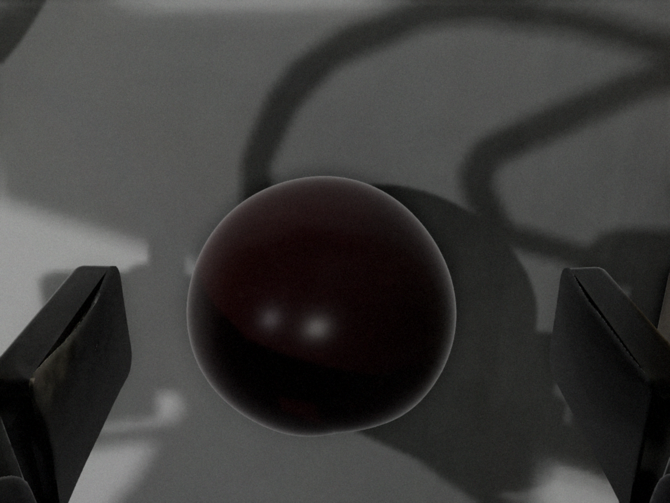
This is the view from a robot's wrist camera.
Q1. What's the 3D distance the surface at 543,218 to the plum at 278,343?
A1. ~7.8 cm

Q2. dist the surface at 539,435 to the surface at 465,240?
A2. About 6.3 cm.

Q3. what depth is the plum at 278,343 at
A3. Maybe 11.3 cm.

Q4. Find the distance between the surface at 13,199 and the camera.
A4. The surface at 13,199 sits about 15.5 cm away.

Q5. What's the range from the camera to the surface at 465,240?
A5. 16.0 cm, roughly.

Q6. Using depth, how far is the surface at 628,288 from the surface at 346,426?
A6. About 8.6 cm, straight-line.

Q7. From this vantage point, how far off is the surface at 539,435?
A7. Roughly 18.1 cm from the viewpoint.

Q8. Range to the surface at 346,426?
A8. 12.3 cm from the camera.

